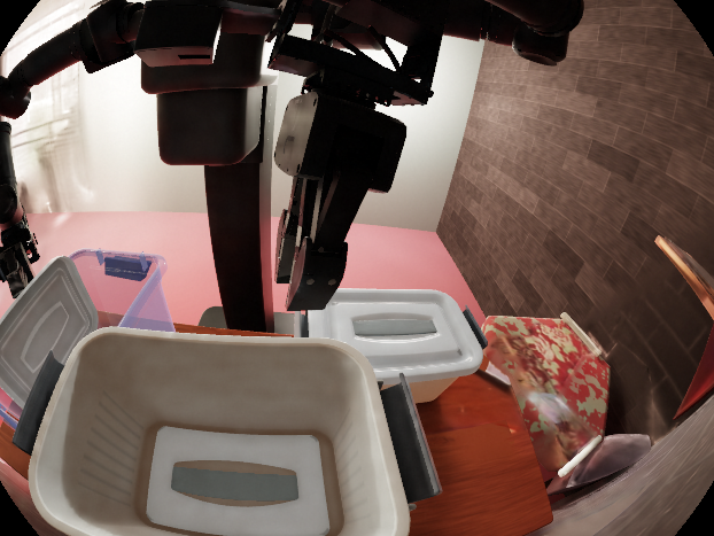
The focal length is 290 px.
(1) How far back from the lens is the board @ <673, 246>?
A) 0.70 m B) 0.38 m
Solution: B
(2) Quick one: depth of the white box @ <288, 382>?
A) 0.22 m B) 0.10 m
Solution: A
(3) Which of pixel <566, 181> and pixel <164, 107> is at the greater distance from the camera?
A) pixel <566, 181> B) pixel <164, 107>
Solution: A
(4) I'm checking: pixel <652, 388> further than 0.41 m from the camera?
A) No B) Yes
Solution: B
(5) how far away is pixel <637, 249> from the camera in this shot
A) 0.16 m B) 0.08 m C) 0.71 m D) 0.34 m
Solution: C
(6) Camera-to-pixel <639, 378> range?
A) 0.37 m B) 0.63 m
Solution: B
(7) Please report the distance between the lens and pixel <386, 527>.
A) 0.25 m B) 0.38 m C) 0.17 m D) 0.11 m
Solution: D
